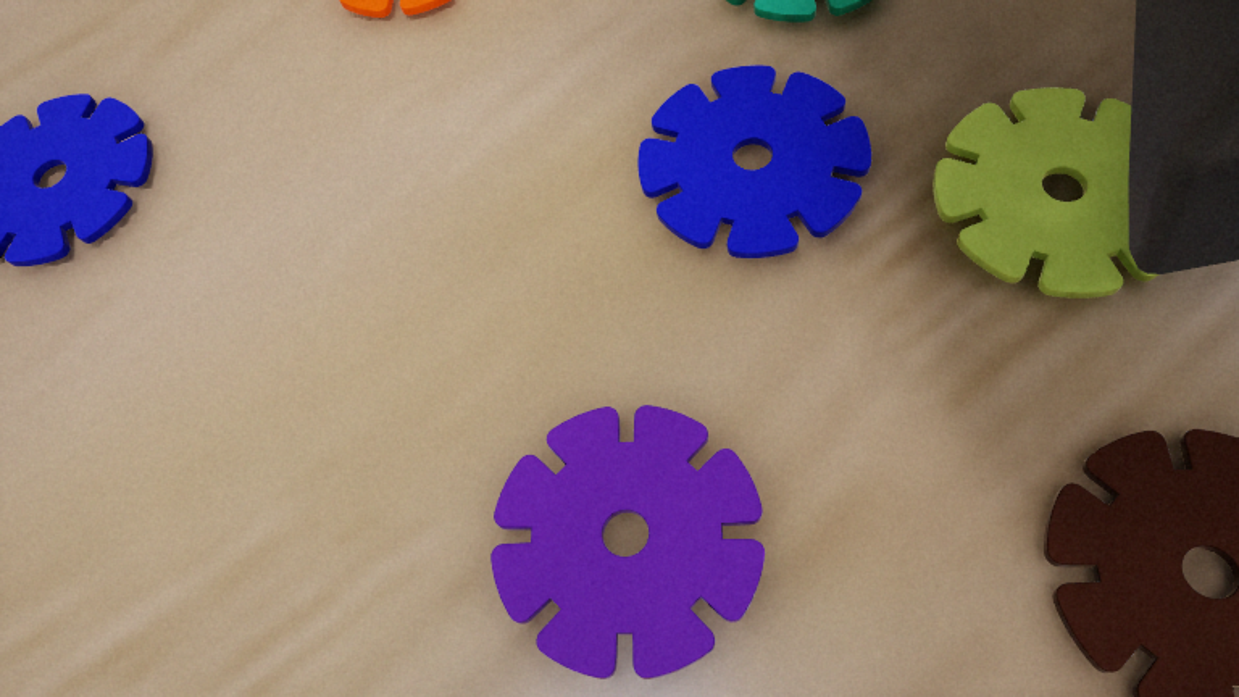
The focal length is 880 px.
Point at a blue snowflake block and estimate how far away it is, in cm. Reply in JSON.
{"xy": [84, 186], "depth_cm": 14.1}
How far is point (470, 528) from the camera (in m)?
0.11
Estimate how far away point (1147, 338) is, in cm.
11.0
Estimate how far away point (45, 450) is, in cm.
12.4
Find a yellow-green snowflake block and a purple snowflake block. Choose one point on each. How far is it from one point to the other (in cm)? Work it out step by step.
Yellow-green snowflake block: at (1004, 168), depth ≈ 12.0 cm
Purple snowflake block: at (575, 500), depth ≈ 10.8 cm
Difference in the image plane ≈ 7.2 cm
Depth difference = 12.0 − 10.8 = 1.2 cm
Total distance = √(difference in the image plane² + depth difference²) = √(7.2² + 1.2²) = 7.3 cm
